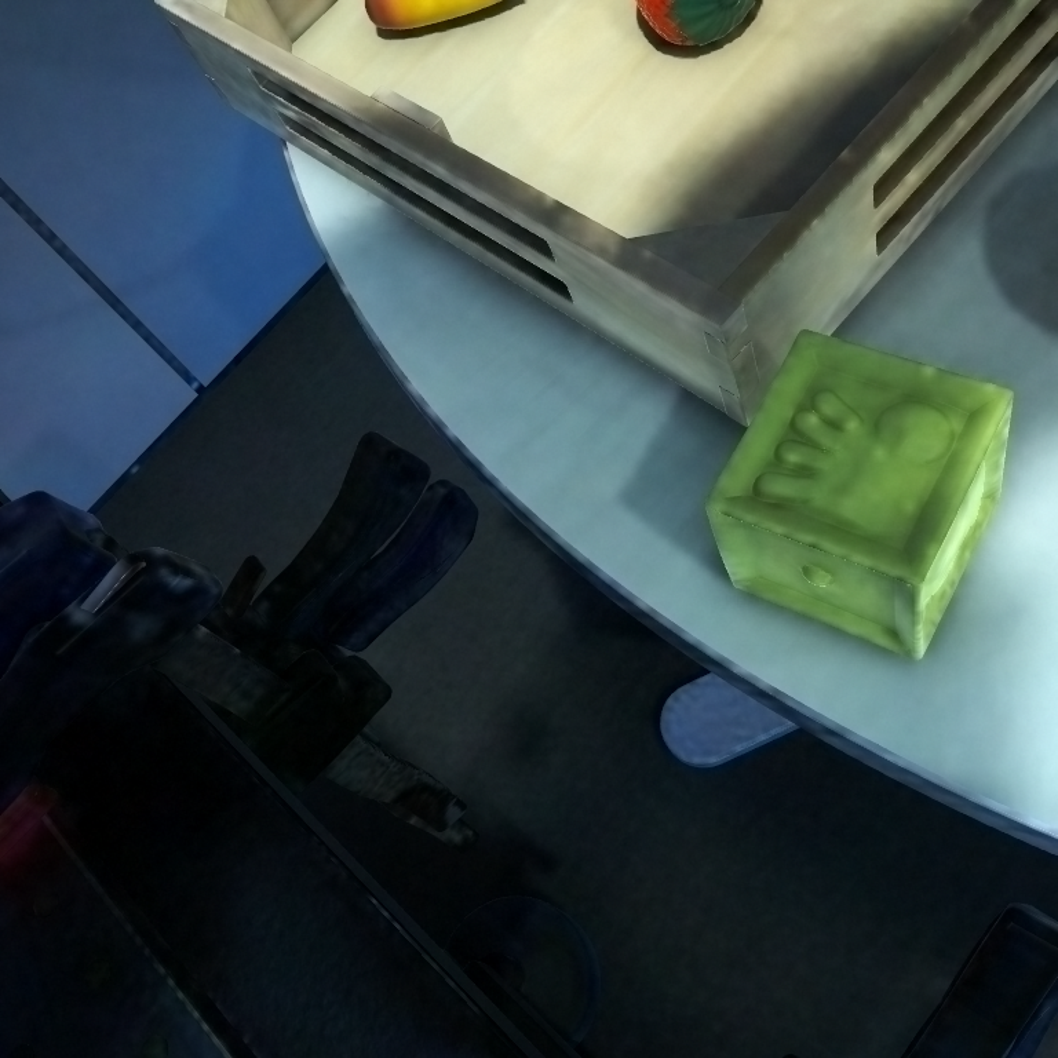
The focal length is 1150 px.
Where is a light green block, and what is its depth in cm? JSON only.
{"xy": [846, 520], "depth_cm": 26.6}
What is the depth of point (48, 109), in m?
1.117
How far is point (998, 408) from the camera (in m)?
0.264
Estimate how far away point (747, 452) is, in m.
0.279
